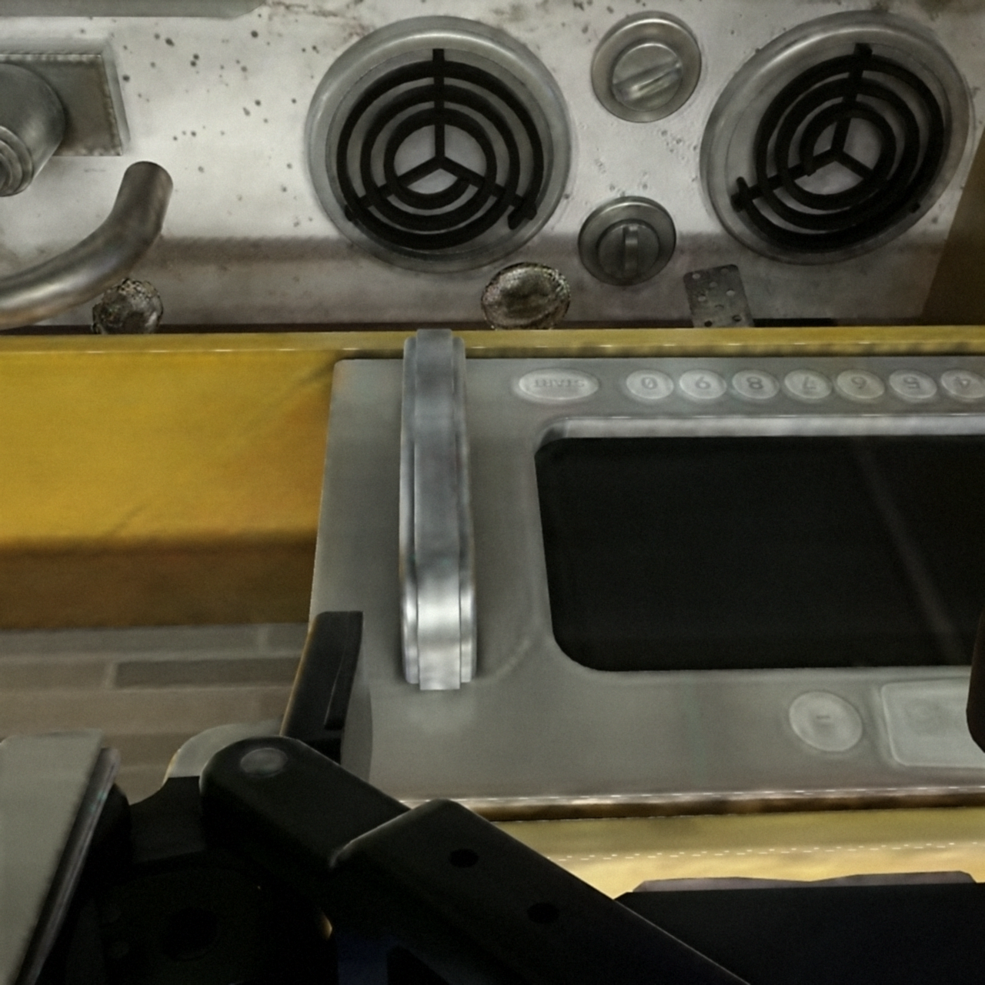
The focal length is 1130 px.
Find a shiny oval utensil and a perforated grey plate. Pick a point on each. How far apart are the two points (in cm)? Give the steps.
Shiny oval utensil: pixel (523, 293), depth ~ 55.5 cm
Perforated grey plate: pixel (723, 281), depth ~ 55.7 cm
Gap across the image ~ 9.9 cm
Depth gap = 55.7 - 55.5 = 0.2 cm
Straight-line distance = sqrt(gap across the image**2 + depth gap**2) = sqrt(9.9**2 + 0.2**2) = 9.9 cm
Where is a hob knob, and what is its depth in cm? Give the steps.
Pixel: (659, 74)
Opposite edges: (646, 37), (646, 111)
Size in the image = 111 - 37 = 74 px
Physical size ~ 3.4 cm
Depth = focal length * physical size / size in the image = 1130 * 3.4 / 74 = 51.9 cm
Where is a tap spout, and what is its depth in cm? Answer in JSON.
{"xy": [153, 191], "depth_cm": 43.1}
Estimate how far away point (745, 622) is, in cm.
28.9
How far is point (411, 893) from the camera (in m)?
0.086
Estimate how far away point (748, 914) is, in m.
0.093
